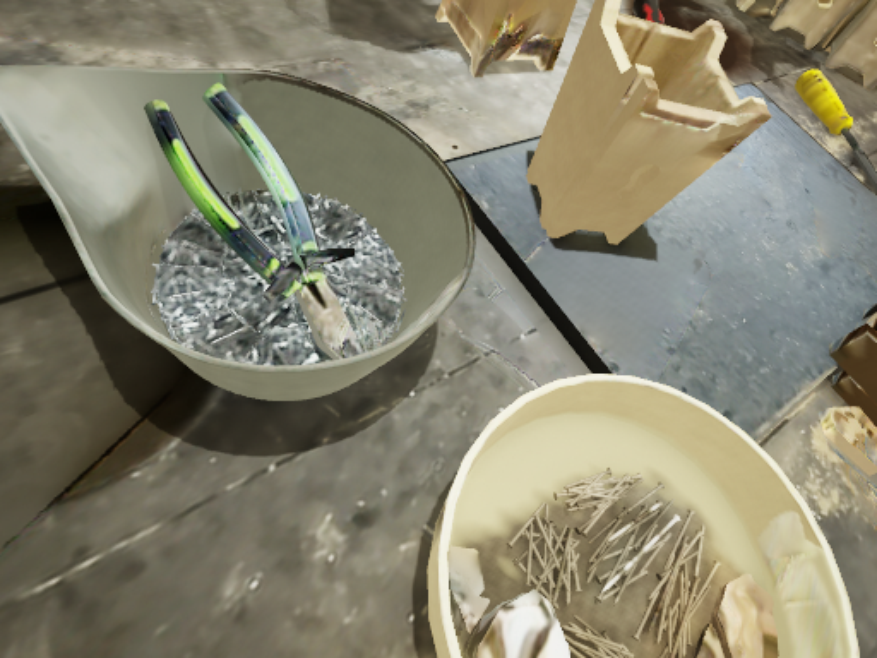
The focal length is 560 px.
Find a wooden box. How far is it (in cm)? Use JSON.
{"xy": [653, 131], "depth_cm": 39.5}
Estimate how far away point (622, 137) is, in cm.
39.9
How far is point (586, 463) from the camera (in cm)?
39.0
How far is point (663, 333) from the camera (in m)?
0.483
